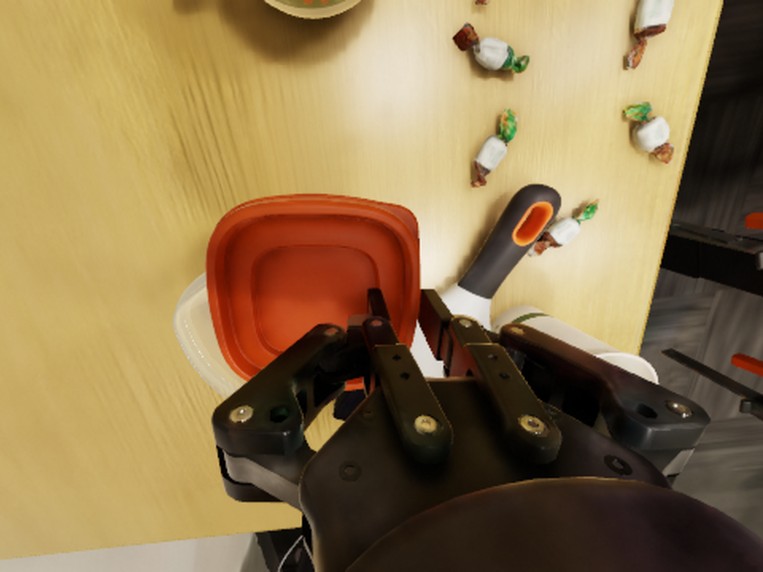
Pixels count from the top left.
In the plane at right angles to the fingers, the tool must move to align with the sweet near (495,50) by 3.1in to the right and 5.7in up.
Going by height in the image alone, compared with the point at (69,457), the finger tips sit higher.
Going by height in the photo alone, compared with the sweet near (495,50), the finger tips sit lower.
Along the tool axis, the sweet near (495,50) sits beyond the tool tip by 4.4in.
